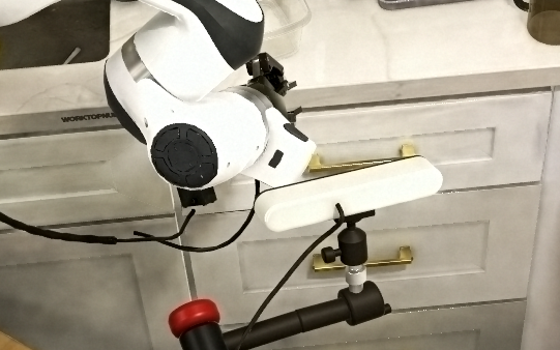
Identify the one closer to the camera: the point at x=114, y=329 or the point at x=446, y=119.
The closer one is the point at x=446, y=119.

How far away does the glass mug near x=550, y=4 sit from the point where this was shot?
Roughly 1.73 m.

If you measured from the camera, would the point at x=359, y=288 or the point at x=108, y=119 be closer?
The point at x=359, y=288.

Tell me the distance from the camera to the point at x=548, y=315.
The camera is 2.22 m from the point at x=548, y=315.

